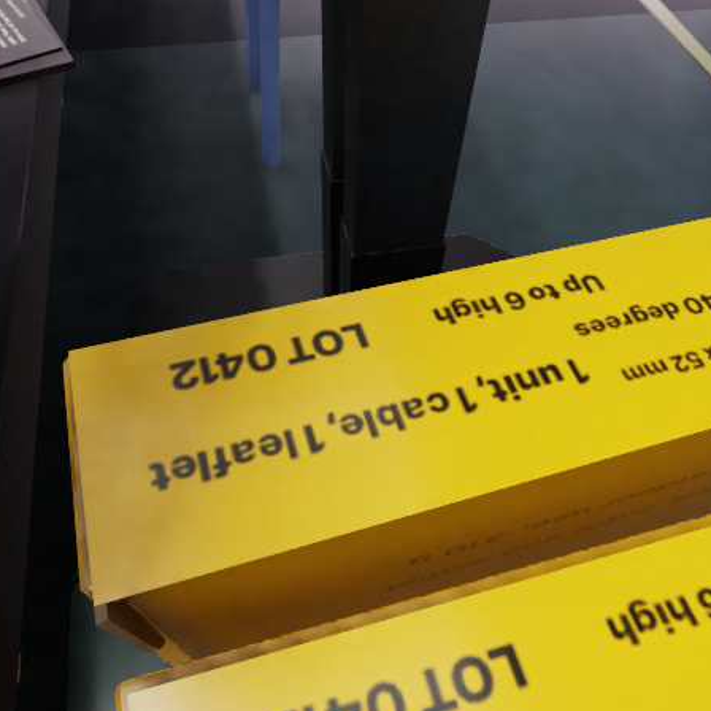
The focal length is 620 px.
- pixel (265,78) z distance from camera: 54.4 in.
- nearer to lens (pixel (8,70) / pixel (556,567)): Pixel (556,567).
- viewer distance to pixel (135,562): 3.7 in.
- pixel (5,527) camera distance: 8.2 in.
